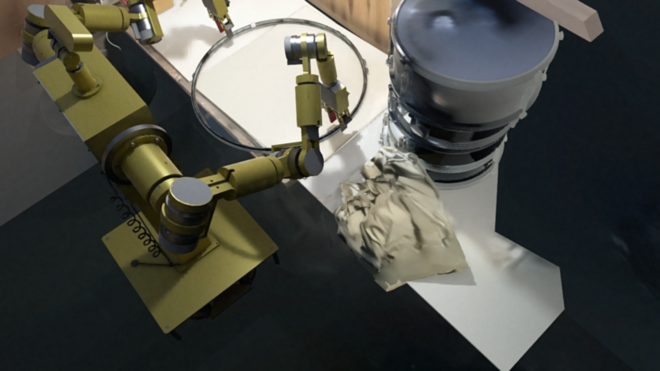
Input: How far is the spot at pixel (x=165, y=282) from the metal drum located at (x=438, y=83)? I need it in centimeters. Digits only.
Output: 128
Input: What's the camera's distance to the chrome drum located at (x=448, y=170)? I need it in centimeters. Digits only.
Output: 148
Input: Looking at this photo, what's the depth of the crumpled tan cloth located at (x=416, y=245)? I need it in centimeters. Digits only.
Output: 142
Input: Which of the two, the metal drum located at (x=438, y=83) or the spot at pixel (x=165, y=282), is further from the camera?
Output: spot at pixel (x=165, y=282)
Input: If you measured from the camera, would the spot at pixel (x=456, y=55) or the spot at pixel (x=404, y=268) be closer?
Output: spot at pixel (x=456, y=55)
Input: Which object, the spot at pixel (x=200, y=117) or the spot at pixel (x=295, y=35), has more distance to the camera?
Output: spot at pixel (x=200, y=117)
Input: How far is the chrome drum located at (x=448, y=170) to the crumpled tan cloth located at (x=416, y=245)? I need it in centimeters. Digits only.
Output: 23
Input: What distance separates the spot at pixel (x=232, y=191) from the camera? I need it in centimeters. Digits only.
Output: 122
